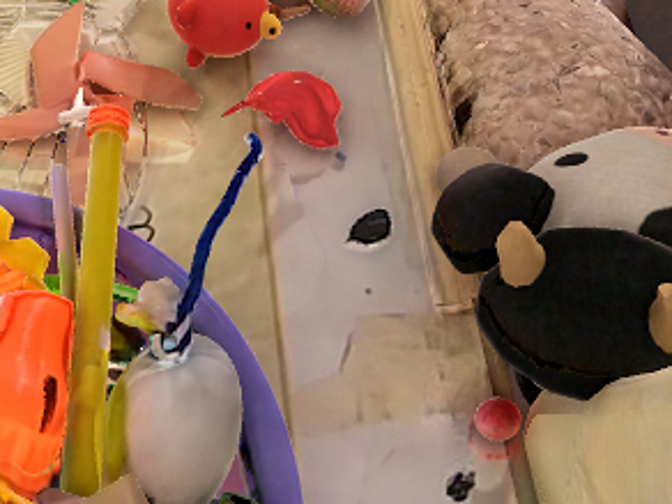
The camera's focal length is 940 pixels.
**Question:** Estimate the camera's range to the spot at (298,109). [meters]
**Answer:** Roughly 0.575 meters.

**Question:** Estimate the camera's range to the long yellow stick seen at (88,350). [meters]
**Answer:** Roughly 0.393 meters.

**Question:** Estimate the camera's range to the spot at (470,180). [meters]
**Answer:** Roughly 0.466 meters.

